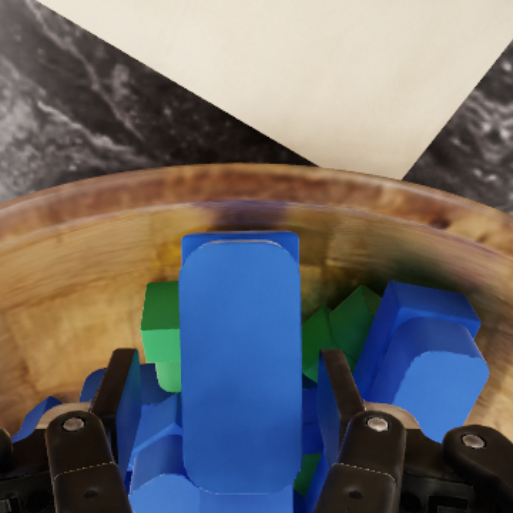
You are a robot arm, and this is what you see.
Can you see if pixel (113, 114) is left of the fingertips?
Yes

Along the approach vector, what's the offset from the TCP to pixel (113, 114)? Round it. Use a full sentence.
To be level with pixel (113, 114), the gripper must still advance 3 inches.

